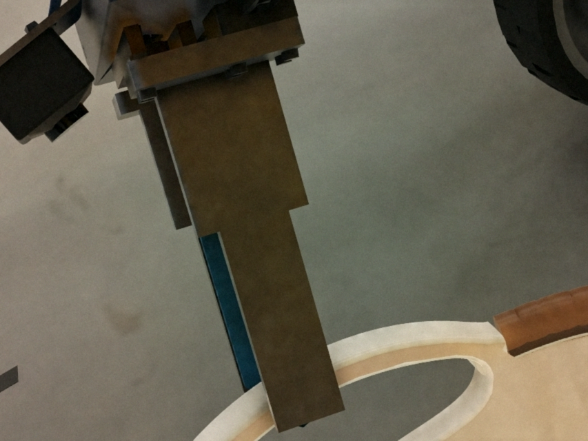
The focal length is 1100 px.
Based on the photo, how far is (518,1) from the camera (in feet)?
1.842

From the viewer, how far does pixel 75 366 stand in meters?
0.626

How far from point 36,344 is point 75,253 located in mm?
90

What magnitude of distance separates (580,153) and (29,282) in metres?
0.359

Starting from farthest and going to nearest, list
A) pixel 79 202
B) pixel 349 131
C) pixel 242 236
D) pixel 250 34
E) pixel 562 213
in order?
1. pixel 79 202
2. pixel 349 131
3. pixel 562 213
4. pixel 242 236
5. pixel 250 34

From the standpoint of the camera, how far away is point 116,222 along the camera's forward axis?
747mm

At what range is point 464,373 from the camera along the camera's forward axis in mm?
509

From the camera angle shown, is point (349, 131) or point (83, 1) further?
point (349, 131)

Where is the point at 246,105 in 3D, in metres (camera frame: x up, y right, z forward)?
(0.026, -0.011, 0.252)

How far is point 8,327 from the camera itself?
68.6 centimetres

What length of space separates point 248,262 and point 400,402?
0.891ft

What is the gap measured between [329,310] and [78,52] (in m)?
0.550

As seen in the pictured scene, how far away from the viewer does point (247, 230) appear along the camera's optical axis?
254 mm

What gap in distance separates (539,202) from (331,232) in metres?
0.123

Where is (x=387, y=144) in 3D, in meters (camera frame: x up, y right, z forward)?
(0.049, 0.060, 0.702)

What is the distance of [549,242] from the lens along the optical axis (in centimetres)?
56.3

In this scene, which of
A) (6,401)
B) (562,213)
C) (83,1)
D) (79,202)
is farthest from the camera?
(79,202)

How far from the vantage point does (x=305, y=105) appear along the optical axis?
2.581 ft

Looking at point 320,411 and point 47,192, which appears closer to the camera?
point 320,411

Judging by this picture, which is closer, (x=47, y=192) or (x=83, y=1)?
(x=83, y=1)

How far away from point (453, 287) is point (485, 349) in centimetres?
27.2

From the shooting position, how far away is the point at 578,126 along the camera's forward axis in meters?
0.640

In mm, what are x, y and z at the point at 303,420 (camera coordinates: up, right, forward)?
(-47, 2, 260)
